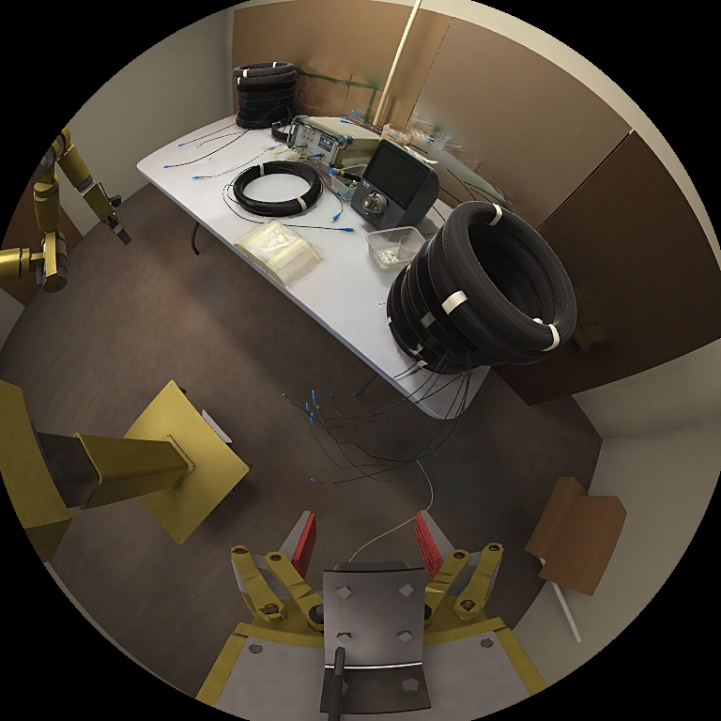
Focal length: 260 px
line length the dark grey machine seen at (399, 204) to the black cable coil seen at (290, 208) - 33 cm.
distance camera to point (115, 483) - 37 cm.
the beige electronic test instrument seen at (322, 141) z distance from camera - 69 cm.
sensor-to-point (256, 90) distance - 66 cm.
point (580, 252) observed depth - 69 cm.
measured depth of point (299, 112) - 94 cm.
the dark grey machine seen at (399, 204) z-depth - 65 cm.
